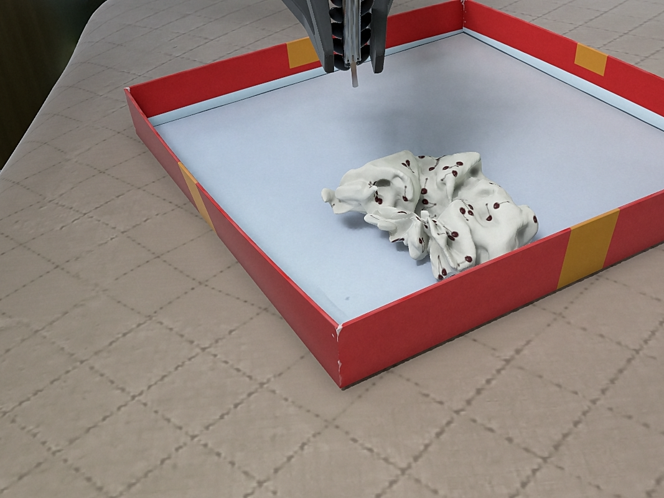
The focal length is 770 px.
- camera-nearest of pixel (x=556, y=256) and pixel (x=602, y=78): Pixel (x=556, y=256)
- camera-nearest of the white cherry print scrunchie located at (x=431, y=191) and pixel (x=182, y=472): Pixel (x=182, y=472)
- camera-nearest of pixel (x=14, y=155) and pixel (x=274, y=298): Pixel (x=274, y=298)
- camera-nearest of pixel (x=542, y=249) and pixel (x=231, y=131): Pixel (x=542, y=249)
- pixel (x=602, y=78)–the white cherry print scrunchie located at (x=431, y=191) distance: 18.2 centimetres
